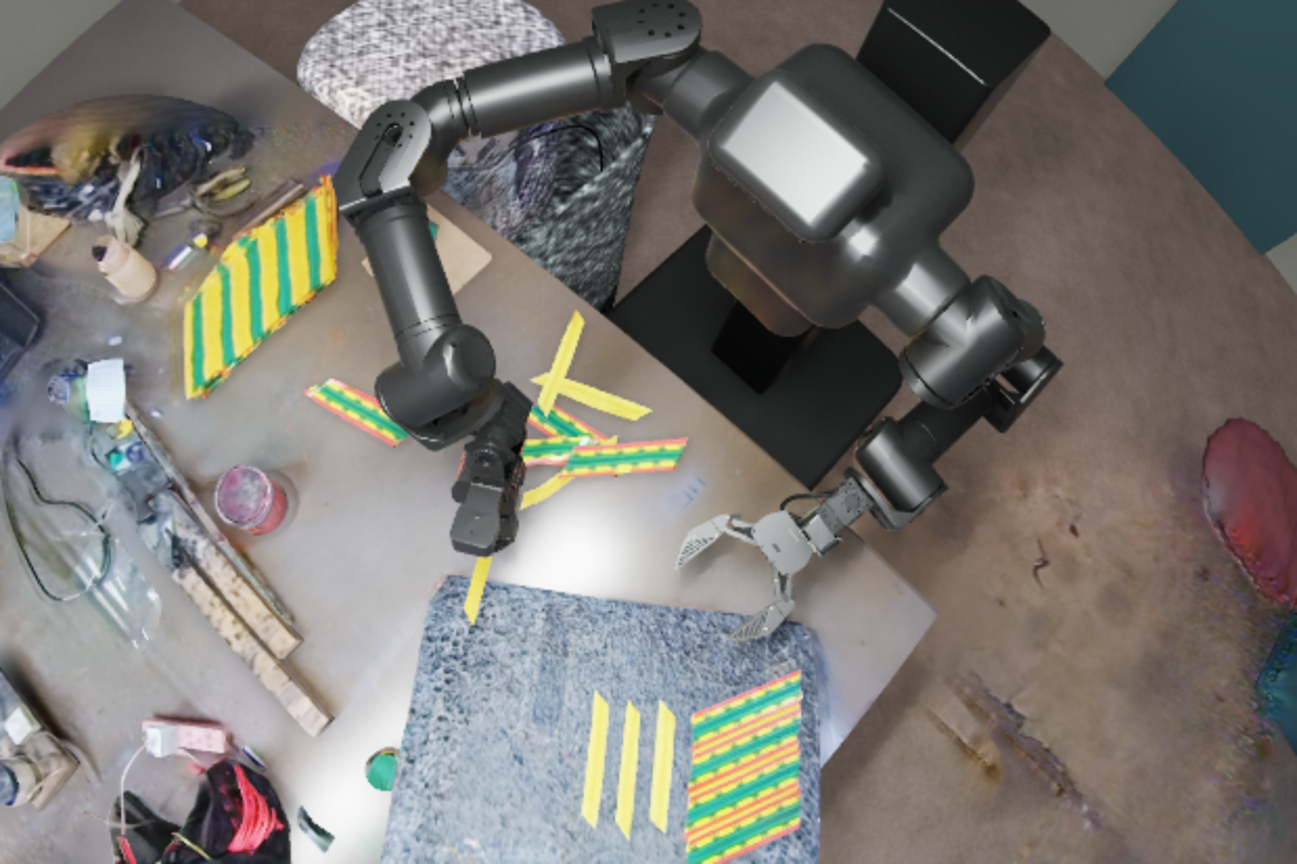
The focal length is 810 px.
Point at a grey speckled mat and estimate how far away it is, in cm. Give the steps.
Position in the image: (484, 733)
Edges: (397, 760), (819, 817)
Apparent size = sqrt((819 - 397)**2 + (817 - 760)**2) = 426 px
Actual size ~ 57.8 cm
Depth = focal length * actual size / apparent size = 810 * 57.8 / 426 = 109.9 cm
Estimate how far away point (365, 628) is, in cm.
116.7
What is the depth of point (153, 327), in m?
1.216
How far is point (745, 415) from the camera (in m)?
1.663
